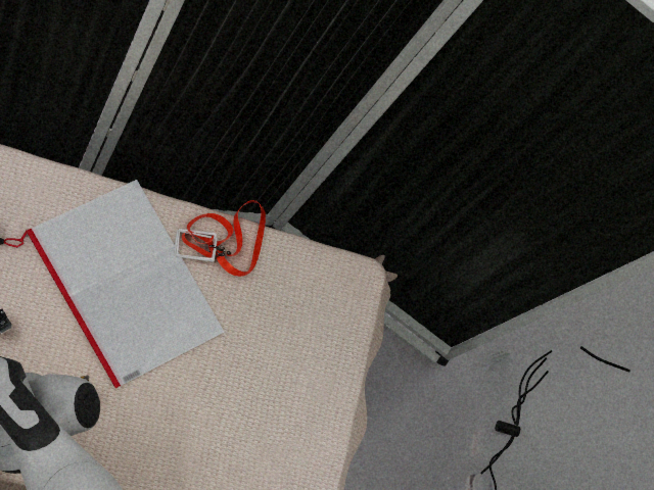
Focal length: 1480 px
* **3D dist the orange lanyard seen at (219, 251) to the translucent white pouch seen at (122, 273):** 0.6 feet.
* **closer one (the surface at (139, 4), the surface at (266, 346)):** The surface at (139, 4).
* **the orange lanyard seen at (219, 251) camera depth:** 8.9 feet.
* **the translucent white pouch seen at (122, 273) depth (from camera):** 8.7 feet.
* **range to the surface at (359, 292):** 9.1 feet.
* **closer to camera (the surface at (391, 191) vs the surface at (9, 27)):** The surface at (9, 27).
